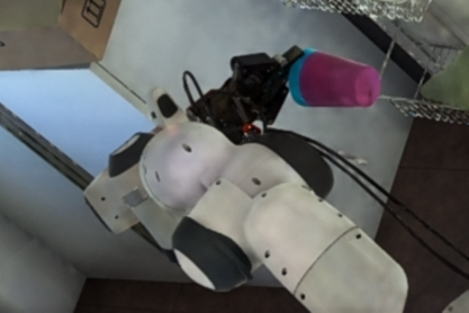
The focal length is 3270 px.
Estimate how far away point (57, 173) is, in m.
5.521
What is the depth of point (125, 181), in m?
4.280
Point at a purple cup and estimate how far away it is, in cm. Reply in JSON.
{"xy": [307, 81], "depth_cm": 441.7}
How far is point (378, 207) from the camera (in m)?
5.583
